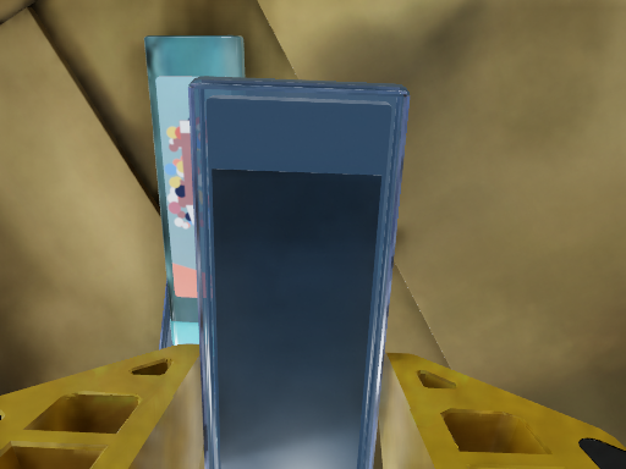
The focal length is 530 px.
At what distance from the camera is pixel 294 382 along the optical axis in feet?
0.29

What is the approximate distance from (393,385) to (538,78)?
12.9 centimetres

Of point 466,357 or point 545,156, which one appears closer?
point 545,156

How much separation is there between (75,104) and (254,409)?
14.6 centimetres

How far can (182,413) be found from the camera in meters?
0.08

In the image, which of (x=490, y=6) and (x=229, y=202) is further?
(x=490, y=6)

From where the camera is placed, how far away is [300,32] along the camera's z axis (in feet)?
0.57

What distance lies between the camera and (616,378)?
204 mm

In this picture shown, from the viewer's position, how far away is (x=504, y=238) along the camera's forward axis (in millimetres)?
191

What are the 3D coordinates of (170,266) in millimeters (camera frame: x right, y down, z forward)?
(-50, 11, 189)

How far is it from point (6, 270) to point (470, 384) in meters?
0.20

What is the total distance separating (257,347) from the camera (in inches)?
3.40

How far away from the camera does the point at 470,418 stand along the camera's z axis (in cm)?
7.5

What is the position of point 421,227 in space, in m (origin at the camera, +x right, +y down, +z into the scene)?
(0.039, -0.002, 0.193)

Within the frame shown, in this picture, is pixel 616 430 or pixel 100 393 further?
pixel 616 430

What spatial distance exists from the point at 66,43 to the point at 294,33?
81mm

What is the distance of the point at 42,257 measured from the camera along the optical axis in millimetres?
212

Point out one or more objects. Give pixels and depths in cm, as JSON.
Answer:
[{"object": "dark blue case", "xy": [317, 281], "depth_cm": 8.2}]
